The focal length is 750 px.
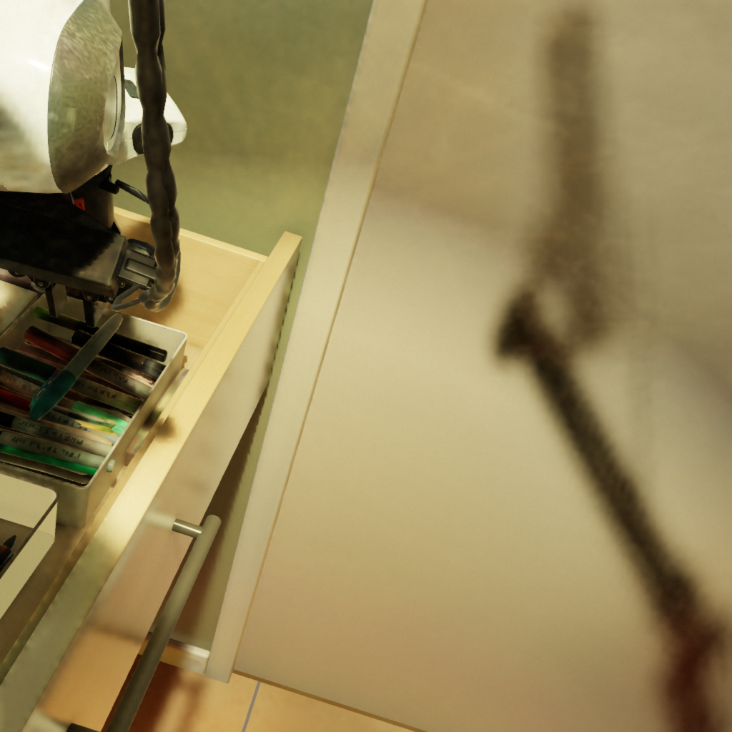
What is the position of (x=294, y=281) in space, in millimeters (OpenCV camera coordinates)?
(-79, -94, 830)

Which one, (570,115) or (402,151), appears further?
(402,151)

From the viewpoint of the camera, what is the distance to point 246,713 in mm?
1268

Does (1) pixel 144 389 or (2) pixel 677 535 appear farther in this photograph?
(2) pixel 677 535

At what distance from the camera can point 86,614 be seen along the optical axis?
390 mm

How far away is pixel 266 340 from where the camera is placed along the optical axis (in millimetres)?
752

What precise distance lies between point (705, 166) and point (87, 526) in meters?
0.638

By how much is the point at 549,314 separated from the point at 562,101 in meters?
0.228

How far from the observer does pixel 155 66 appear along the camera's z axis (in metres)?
0.246

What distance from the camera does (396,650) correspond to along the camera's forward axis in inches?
47.56

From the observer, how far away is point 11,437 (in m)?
0.608

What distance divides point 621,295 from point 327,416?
1.262 ft

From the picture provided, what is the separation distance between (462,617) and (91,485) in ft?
2.351

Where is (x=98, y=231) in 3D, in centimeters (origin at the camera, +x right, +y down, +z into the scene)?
(-16.6, -8.3, 46.4)

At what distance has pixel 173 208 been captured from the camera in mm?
303

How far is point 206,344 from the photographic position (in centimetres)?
62.7

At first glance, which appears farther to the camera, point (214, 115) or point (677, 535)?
point (677, 535)
